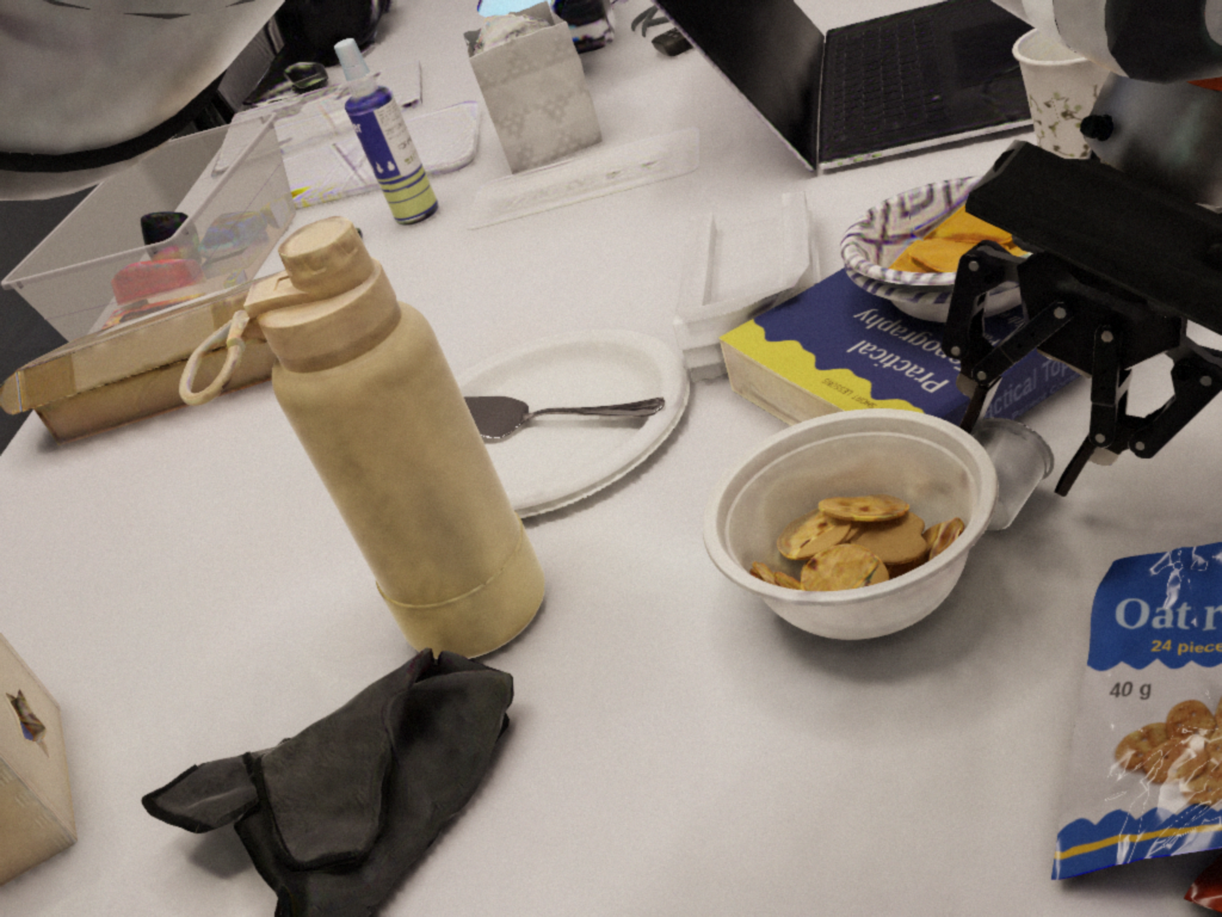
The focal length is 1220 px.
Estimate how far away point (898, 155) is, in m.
1.087
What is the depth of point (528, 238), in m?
1.187
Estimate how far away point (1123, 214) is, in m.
0.497
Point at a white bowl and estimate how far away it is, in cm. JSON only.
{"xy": [875, 450], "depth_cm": 69.6}
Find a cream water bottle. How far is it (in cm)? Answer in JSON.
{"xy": [420, 473], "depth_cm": 64.5}
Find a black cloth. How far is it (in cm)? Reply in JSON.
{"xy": [409, 755], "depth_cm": 62.0}
